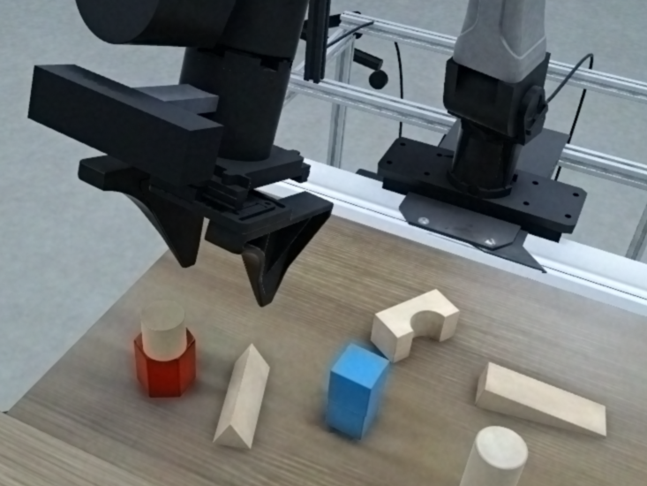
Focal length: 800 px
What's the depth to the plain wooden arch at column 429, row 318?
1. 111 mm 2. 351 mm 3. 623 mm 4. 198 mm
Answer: 3.
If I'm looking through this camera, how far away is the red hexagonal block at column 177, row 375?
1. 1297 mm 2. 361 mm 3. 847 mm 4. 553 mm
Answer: 4.
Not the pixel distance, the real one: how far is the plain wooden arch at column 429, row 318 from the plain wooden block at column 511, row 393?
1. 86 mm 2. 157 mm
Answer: 1.
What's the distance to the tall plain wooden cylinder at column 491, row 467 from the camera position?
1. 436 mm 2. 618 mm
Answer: 1.
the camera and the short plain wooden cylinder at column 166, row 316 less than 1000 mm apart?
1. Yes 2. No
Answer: 1.
